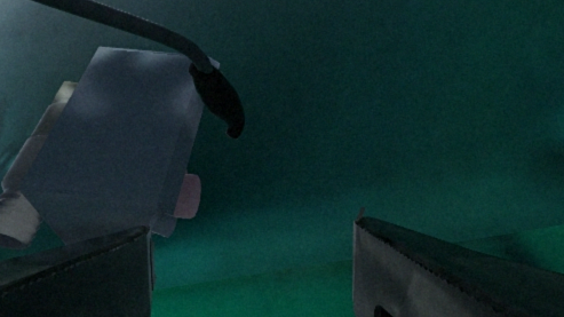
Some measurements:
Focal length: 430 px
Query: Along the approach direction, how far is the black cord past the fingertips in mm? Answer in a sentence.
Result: The approach-axis offset between the TCP and the black cord is 79 mm.
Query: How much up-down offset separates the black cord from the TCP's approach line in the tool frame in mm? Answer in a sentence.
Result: The up/down offset of the black cord from the tool axis, in the gripper's frame, is 17 mm up.
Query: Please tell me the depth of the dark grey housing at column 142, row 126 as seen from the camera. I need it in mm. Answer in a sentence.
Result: The dark grey housing lies at roughly 188 mm from the camera.
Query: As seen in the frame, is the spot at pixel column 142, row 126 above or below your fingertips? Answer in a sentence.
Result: The spot at pixel column 142, row 126 appears above the fingertips in the frame.
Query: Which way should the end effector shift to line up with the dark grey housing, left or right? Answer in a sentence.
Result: With the gripper as reference, the dark grey housing sits to the left.
